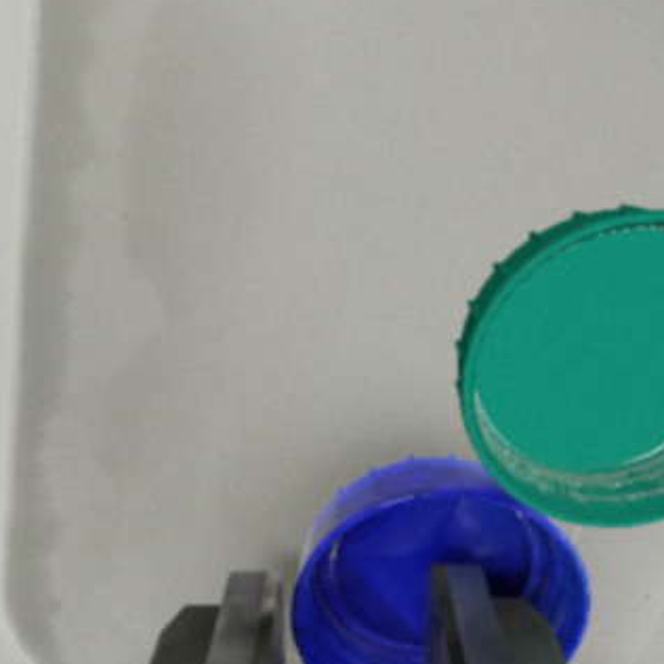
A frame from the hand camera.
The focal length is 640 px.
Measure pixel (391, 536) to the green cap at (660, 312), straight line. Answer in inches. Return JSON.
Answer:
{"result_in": 1.9}
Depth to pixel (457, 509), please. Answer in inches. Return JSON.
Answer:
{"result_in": 3.7}
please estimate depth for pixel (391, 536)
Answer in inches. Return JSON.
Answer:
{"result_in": 3.8}
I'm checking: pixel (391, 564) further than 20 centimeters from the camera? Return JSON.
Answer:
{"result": false}
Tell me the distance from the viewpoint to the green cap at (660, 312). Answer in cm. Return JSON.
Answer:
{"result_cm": 8.4}
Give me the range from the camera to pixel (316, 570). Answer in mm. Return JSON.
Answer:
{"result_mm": 97}
